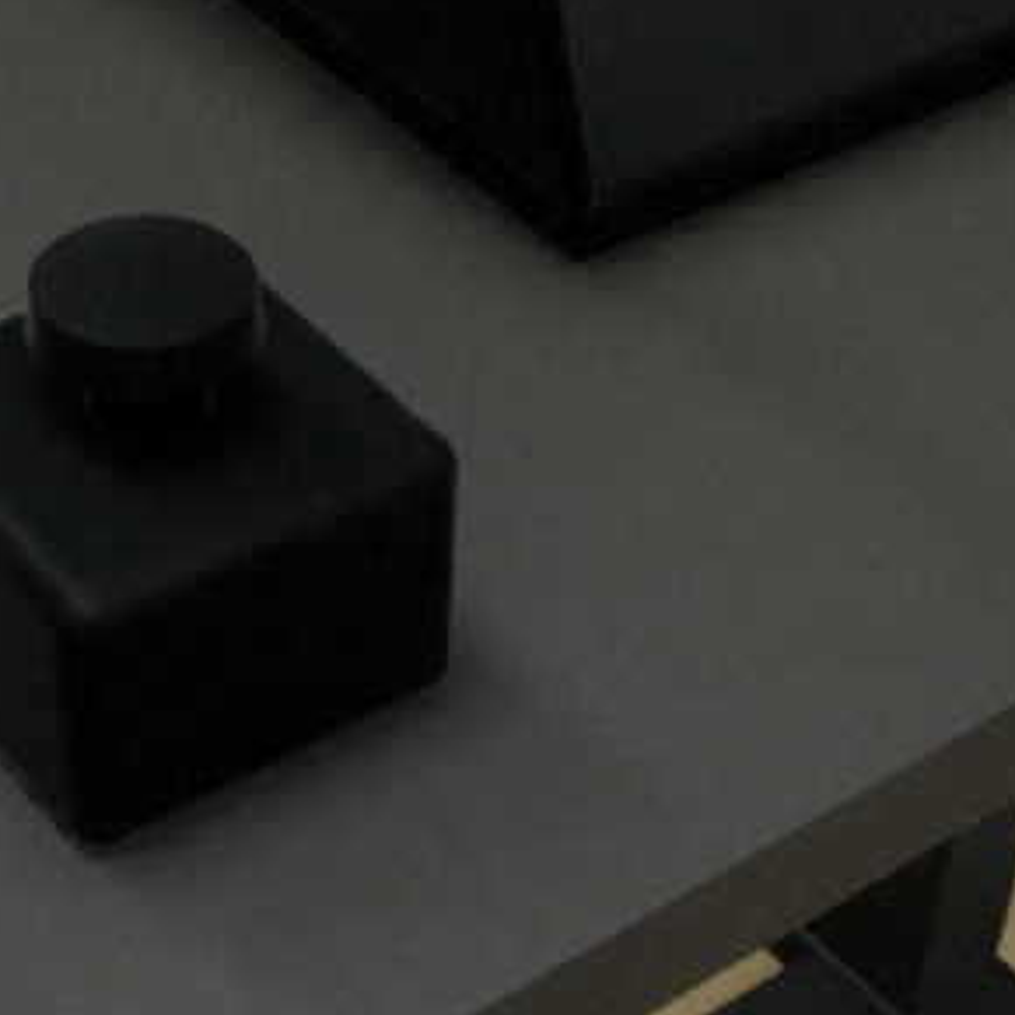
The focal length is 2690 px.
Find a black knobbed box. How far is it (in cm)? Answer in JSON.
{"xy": [222, 586], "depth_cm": 43.9}
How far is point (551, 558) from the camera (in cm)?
52.6
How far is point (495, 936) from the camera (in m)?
0.456
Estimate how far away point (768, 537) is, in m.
0.532
